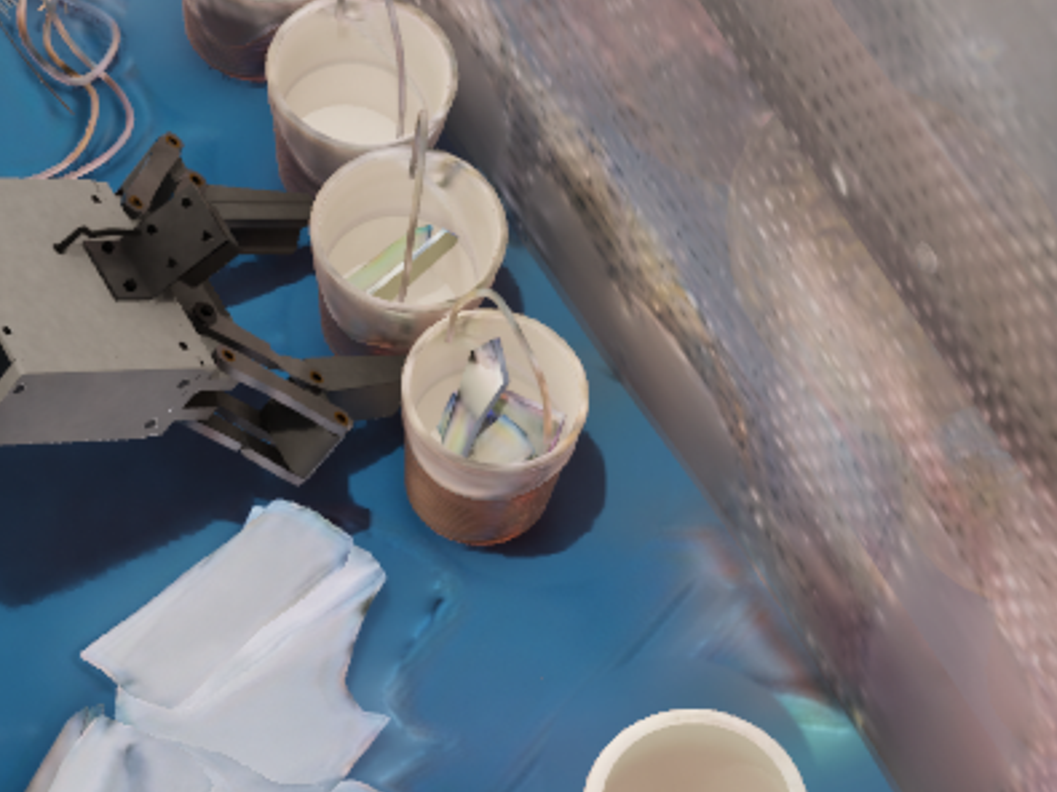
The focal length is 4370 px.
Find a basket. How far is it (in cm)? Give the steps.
Location: (354, 103)
Edge pixels: (267, 99), (435, 22)
Size in the image = sqrt((435 - 267)^2 + (99 - 22)^2) = 185 px
True size ≈ 7.3 cm
Distance = focal length * true size / size in the image = 4370 * 7.3 / 185 = 172.4 cm
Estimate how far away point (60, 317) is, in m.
1.522
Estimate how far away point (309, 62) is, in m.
1.721
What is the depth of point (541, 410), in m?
1.633
